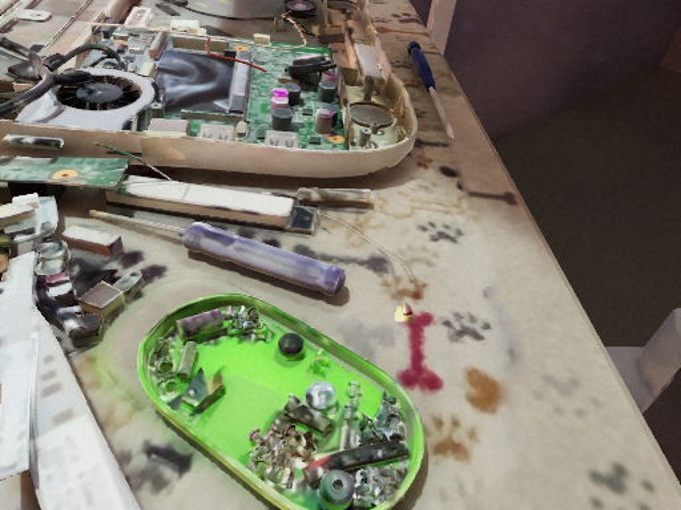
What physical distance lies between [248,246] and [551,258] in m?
0.112

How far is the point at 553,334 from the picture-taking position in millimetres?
164

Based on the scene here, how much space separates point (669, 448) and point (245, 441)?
0.559m

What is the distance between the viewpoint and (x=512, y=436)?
13.5 centimetres

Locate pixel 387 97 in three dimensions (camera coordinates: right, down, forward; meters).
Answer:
(0.024, -0.081, 0.265)

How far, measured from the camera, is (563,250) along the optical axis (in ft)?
4.597

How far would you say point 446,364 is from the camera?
150 mm

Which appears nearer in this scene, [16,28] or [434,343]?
[434,343]

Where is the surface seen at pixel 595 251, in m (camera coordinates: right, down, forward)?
(0.698, -0.009, 1.412)

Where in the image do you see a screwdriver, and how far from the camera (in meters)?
(224,241), 0.166 meters

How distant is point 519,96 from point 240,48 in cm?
165.2

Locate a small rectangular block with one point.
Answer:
[76,233]

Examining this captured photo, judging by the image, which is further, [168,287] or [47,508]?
[168,287]

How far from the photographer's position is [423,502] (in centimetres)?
11.9

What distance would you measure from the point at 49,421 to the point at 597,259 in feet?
4.855

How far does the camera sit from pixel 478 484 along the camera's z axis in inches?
4.89

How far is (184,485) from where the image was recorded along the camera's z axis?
11.7 centimetres

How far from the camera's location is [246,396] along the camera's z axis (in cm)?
13.3

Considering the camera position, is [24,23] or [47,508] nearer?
[47,508]
